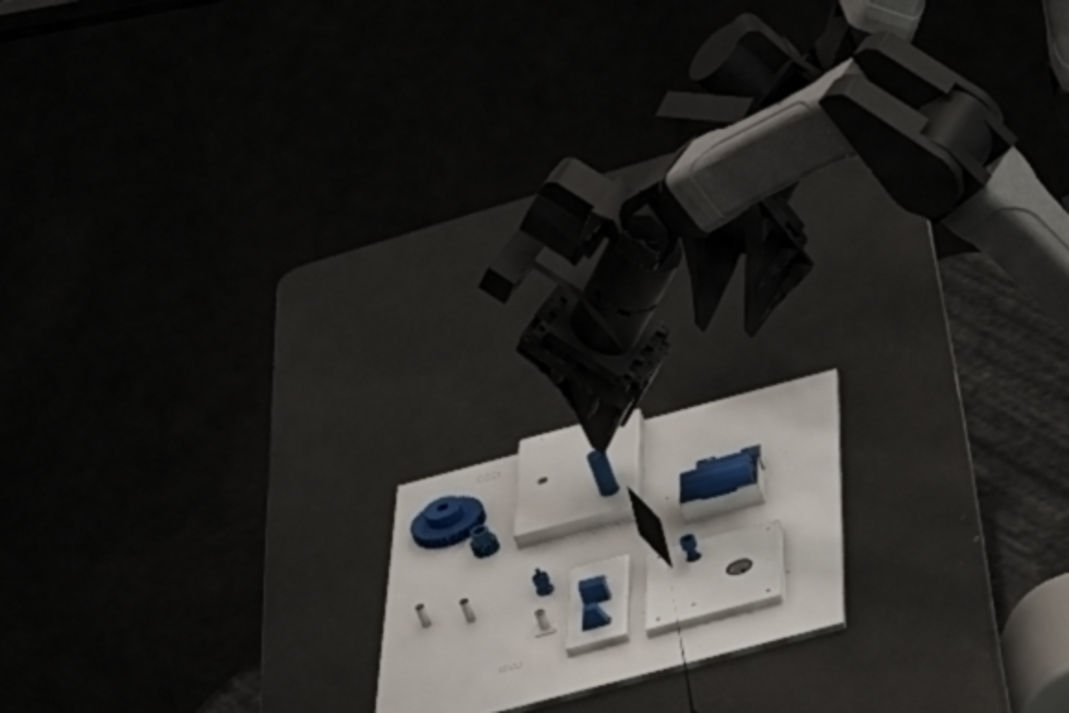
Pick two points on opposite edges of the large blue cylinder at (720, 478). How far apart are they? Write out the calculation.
Real size ≈ 6.2 cm
Edge pixels: (680, 489), (755, 469)
Size in the image = sqrt((755 - 680)^2 + (489 - 469)^2) = 78 px
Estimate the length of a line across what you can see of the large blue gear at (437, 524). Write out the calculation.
Real size ≈ 6.4 cm
Edge pixels: (411, 533), (484, 509)
Size in the image = sqrt((484 - 411)^2 + (533 - 509)^2) = 77 px
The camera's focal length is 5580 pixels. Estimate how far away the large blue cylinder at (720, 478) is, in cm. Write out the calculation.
Distance from the camera = focal length * real size / size in the image = 5580 * 6.2 / 78 = 443.5 cm
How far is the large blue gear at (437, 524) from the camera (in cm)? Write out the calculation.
Distance from the camera = focal length * real size / size in the image = 5580 * 6.4 / 77 = 463.8 cm
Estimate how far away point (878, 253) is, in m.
4.759
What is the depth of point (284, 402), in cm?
487.0
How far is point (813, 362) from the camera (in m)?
4.643
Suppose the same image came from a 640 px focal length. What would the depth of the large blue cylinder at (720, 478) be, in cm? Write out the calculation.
Distance from the camera = focal length * real size / size in the image = 640 * 6.2 / 78 = 50.9 cm
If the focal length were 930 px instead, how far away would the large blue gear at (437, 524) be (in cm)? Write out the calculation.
Distance from the camera = focal length * real size / size in the image = 930 * 6.4 / 77 = 77.3 cm
